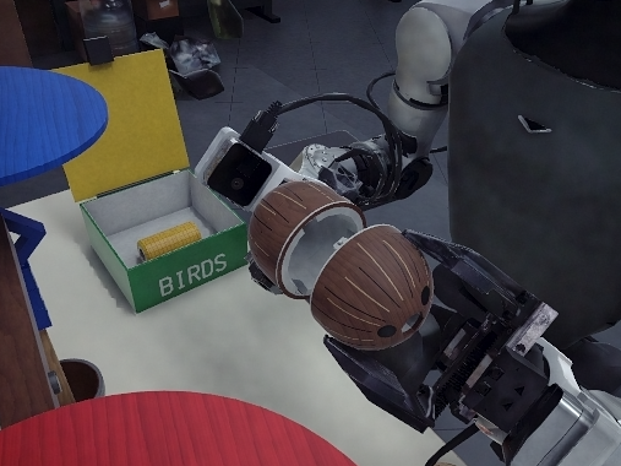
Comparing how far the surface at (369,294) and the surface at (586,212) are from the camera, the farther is the surface at (586,212).
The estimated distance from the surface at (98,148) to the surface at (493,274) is 50.3 centimeters.
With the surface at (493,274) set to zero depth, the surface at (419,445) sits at 18.7 centimeters.
